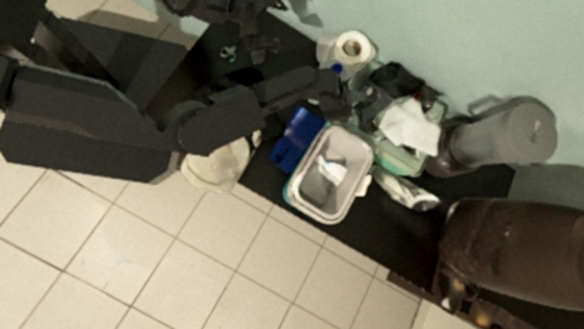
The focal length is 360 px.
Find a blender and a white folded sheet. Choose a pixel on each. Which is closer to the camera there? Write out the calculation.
Blender: pixel (534, 128), depth ≈ 89.1 cm
White folded sheet: pixel (408, 119), depth ≈ 111.0 cm
Compare the depths: 89.1 < 111.0
Closer to the camera: blender
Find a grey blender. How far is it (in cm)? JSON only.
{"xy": [438, 162], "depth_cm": 116.9}
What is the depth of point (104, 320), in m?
1.489
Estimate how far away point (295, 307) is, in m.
1.692
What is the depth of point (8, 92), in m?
0.548
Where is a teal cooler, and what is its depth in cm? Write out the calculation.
Location: (343, 144)
Edges: (306, 213), (354, 134)
Span in pixels = sqrt((354 - 306)^2 + (213 - 134)^2) = 92 px
Real span ≈ 25.2 cm
Depth = focal length * real span / span in pixels = 360 * 25.2 / 92 = 98.6 cm
